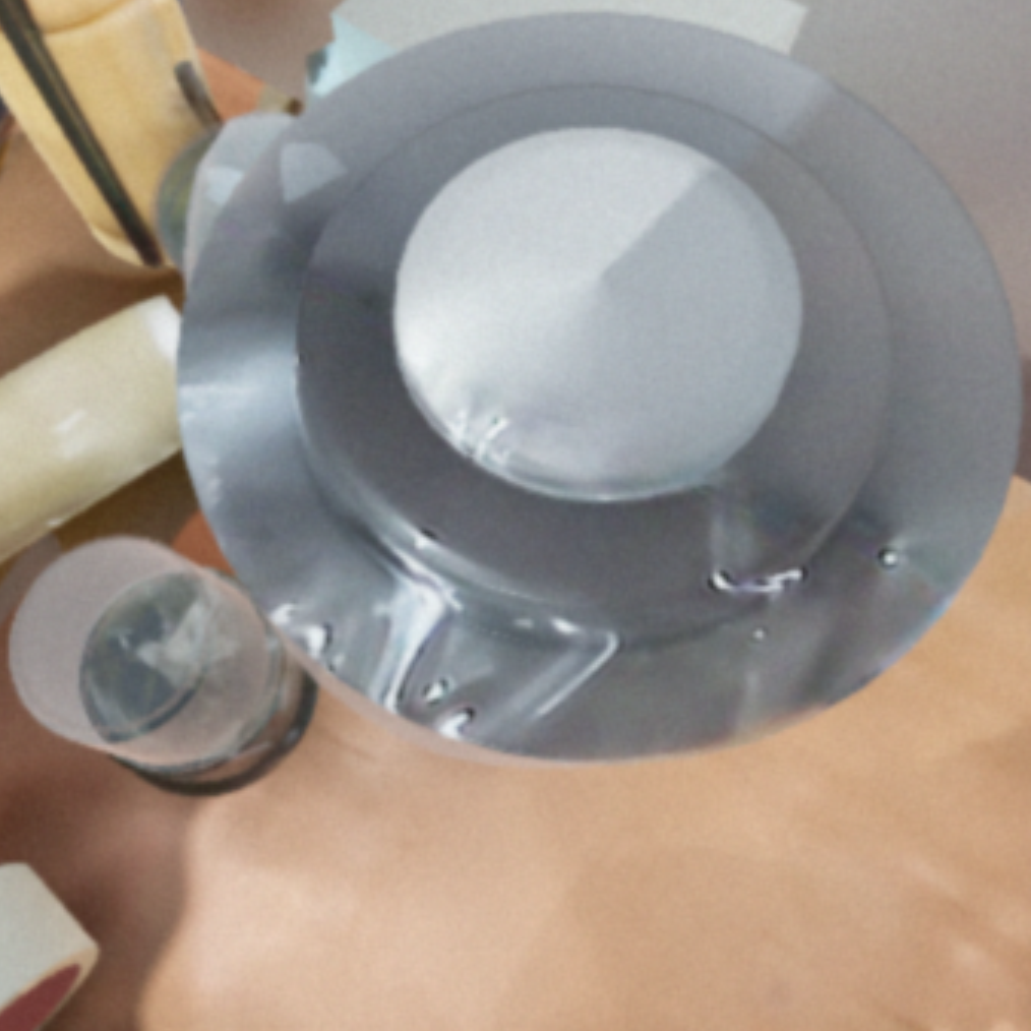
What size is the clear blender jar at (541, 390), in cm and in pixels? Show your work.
Physical size: about 13.9 cm
Opposite edges: (176, 390), (1021, 390)
Apparent size = 1021 - 176 = 845 px
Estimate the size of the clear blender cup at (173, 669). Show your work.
Physical size: about 10.0 cm
Opposite edges: (24, 595), (265, 716)
Apparent size = sqrt((265 - 24)^2 + (716 - 595)^2) = 270 px
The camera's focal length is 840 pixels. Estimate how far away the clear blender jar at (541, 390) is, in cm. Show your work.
Depth = focal length * physical size / apparent size = 840 * 13.9 / 845 = 13.8 cm
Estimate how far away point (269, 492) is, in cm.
14.1
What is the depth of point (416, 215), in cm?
14.6
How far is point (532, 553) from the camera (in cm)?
12.7
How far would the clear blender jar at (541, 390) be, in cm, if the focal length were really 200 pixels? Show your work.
Depth = focal length * physical size / apparent size = 200 * 13.9 / 845 = 3.3 cm
